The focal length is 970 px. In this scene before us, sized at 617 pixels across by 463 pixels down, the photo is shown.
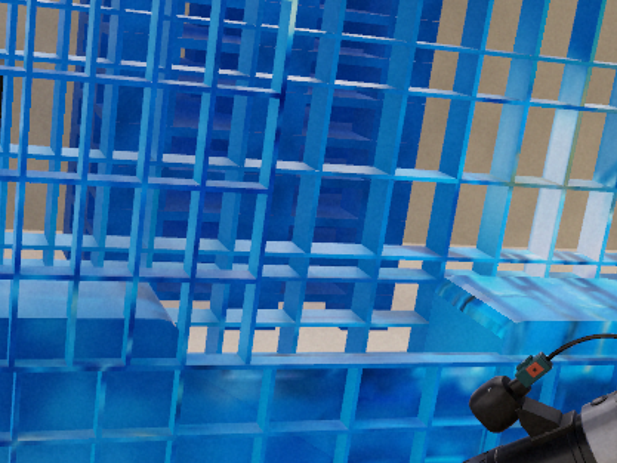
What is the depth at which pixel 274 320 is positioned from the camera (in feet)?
2.649

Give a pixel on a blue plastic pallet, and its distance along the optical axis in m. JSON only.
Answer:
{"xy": [37, 366], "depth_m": 0.610}

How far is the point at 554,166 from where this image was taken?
88.1 cm

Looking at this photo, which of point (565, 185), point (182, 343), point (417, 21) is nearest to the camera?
point (182, 343)

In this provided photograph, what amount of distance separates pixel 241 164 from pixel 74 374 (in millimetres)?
216

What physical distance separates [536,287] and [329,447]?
9.76 inches

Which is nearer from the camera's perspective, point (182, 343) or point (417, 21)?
point (182, 343)

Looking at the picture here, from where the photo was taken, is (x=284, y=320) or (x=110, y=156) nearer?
(x=110, y=156)

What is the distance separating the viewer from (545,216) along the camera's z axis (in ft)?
2.921

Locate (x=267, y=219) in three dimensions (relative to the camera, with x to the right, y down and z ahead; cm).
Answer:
(-2.8, -0.8, 63.9)

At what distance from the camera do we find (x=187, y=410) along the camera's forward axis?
2.211 ft

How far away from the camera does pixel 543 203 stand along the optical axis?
0.893m

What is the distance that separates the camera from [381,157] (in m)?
0.819

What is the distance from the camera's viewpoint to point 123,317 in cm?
63.7

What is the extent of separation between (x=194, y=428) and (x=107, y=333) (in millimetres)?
97

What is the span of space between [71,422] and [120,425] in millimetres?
34

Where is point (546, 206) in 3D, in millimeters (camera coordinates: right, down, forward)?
(213, -23, 889)

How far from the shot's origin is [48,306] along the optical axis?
0.635 metres
